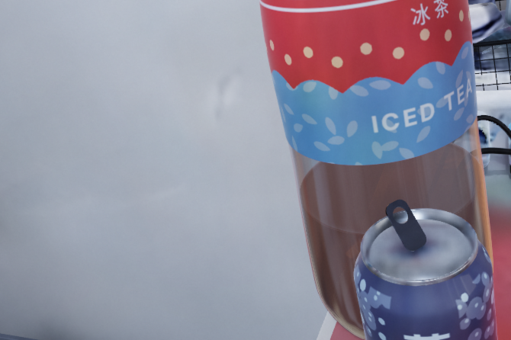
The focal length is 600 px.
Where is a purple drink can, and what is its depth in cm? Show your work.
Location: (444, 281)
Opposite edges: (354, 271), (492, 271)
Apparent span = 492 - 354 = 138 px
Physical span ≈ 6.2 cm
Depth = focal length · physical span / apparent span = 600 · 6.2 / 138 = 27.0 cm
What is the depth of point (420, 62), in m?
0.281
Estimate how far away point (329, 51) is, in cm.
27.9
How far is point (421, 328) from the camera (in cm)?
25.5
